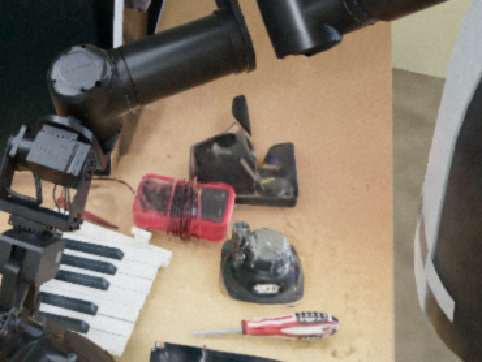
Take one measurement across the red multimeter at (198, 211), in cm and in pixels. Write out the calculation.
True span ≈ 6.9 cm
Edge pixels: (180, 208), (230, 218)
Apparent span = √((230 − 180)² + (218 − 208)²) = 51 px
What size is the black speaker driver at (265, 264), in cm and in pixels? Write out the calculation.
True span ≈ 11.1 cm
Edge pixels: (221, 259), (304, 270)
Apparent span = √((304 − 221)² + (270 − 259)²) = 84 px
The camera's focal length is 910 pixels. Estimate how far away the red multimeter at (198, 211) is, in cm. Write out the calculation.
Distance from the camera = focal length × true span ÷ apparent span = 910 × 6.9 ÷ 51 = 123.1 cm
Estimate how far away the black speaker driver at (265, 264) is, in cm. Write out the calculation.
Distance from the camera = focal length × true span ÷ apparent span = 910 × 11.1 ÷ 84 = 120.2 cm
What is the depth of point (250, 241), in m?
1.16
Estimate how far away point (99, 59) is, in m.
1.00
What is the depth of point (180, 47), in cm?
101.5
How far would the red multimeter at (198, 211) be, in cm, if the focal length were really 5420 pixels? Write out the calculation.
Distance from the camera = focal length × true span ÷ apparent span = 5420 × 6.9 ÷ 51 = 733.3 cm
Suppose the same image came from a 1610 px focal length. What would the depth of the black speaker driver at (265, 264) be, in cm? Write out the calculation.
Distance from the camera = focal length × true span ÷ apparent span = 1610 × 11.1 ÷ 84 = 212.8 cm
